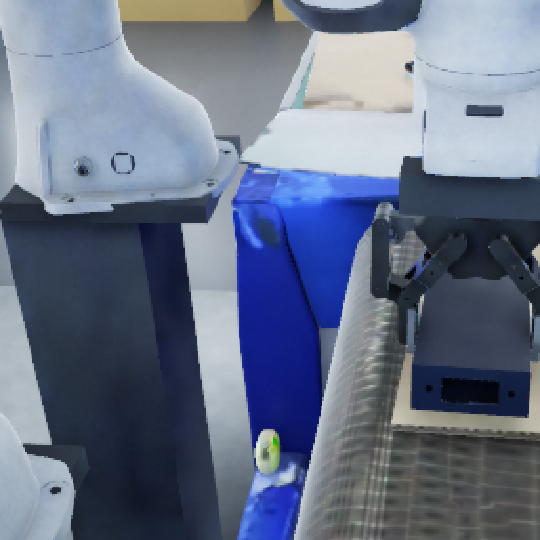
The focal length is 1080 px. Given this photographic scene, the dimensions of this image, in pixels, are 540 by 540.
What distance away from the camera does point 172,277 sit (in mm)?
1176

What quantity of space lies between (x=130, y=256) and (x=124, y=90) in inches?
6.39

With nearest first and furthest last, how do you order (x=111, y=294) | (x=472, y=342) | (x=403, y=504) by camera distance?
(x=403, y=504) < (x=472, y=342) < (x=111, y=294)

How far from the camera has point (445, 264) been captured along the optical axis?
2.257 ft

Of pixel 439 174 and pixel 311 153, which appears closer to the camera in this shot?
pixel 439 174

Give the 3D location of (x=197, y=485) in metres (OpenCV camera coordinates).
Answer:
(-0.087, 0.260, 1.297)

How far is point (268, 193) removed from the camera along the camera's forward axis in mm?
1043

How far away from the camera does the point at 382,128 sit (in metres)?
1.143

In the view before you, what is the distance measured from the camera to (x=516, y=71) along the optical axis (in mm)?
594

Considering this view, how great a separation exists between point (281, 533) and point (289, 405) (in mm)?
139

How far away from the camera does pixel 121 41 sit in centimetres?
104.4

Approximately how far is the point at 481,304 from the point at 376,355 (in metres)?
0.094

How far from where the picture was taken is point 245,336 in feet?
3.591

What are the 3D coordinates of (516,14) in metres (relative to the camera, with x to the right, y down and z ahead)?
(0.133, -0.139, 0.582)

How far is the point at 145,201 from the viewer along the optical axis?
3.387ft

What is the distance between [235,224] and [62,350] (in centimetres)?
25.7

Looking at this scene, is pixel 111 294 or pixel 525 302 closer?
pixel 525 302

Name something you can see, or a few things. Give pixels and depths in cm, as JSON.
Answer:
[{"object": "white sheet", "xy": [327, 134], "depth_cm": 114.4}]
